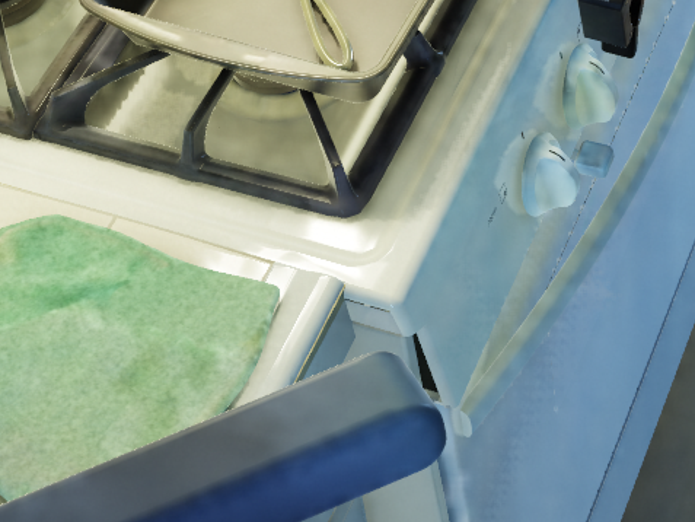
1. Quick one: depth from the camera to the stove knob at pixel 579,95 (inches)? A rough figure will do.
Somewhere near 46 inches.
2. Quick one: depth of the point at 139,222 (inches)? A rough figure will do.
Somewhere near 42 inches.
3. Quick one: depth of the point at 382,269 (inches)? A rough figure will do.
Somewhere near 41 inches.
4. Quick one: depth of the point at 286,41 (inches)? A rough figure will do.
Somewhere near 44 inches.
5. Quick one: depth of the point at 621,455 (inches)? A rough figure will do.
Somewhere near 67 inches.
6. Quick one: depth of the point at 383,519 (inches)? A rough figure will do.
Somewhere near 49 inches.
